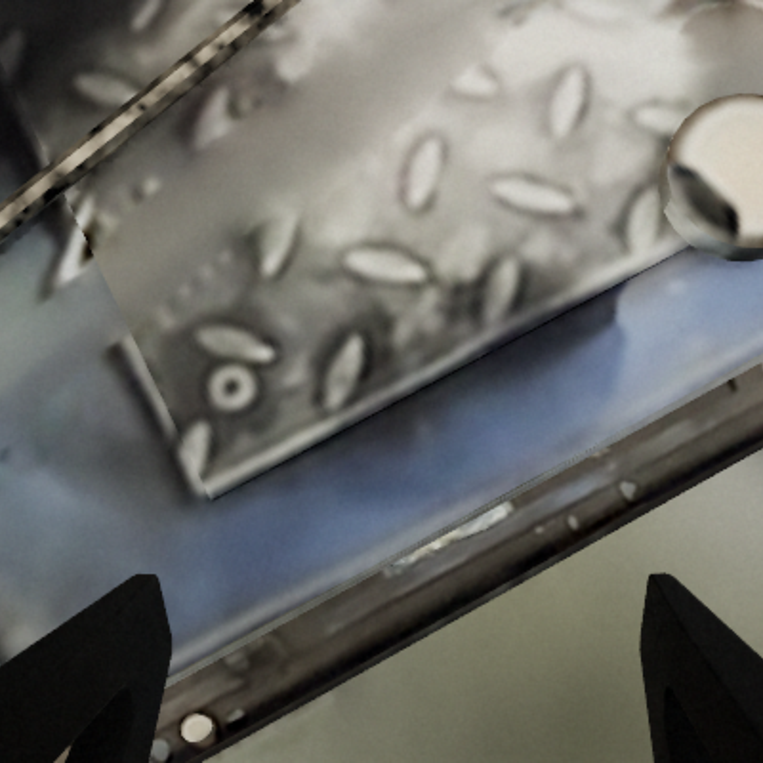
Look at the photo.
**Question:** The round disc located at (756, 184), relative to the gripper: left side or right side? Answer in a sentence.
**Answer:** Compared with the jaws, the round disc located at (756, 184) is off to the right.

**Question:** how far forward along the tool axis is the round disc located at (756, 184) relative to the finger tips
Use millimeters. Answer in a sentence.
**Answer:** The gripper's remaining advance to be level with the round disc located at (756, 184) is 136 mm.

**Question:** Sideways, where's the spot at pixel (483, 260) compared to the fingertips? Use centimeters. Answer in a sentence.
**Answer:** The arm's lateral step to align the jaws with the spot at pixel (483, 260) is 1.3 cm to the right.

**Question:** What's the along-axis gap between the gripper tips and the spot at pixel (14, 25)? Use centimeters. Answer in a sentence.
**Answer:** The fingertips would come level with the spot at pixel (14, 25) after a forward move of 18.5 cm.

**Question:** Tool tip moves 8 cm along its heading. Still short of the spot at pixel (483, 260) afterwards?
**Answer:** Yes.

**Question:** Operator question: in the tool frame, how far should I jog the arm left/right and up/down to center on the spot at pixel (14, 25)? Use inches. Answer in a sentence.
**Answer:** The sideways and vertical offset from the gripper's axis to the spot at pixel (14, 25) is 4.9 in to the left and 2.0 in up.

